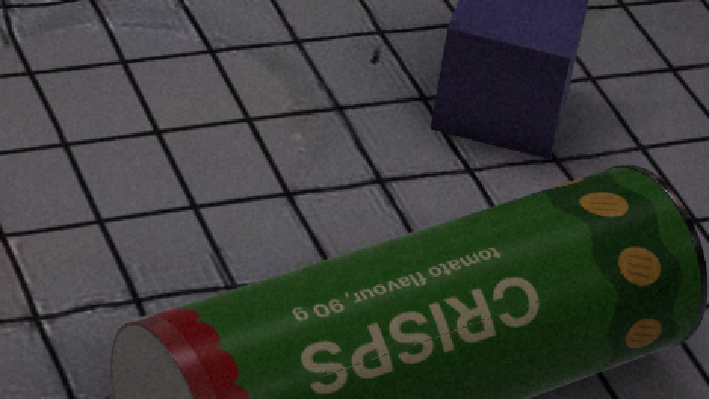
Input: If you measured straight from point (352,109) to the purple cube at pixel (510,89) with a ruler, what would you get?
Output: 6.9 centimeters
Input: If you measured straight from point (637,29) to point (696,375) with a ruler, what would you get?
Output: 22.1 centimeters
Input: If you measured straight from point (419,174) to point (29,281) with a ruler, what would you get?
Output: 17.1 centimeters
Input: If you measured straight from point (611,44) to point (597,77) with a ruler, what would you get?
Output: 2.7 centimeters
Input: Is the purple cube at pixel (510,89) out past 40 centimeters from the camera? True or false?
Output: true
Input: What's the range from the camera to point (597,77)?
Output: 102.4 centimeters
Input: Out of point (611,44) and point (29,281), which one is the farther away?
Output: point (611,44)
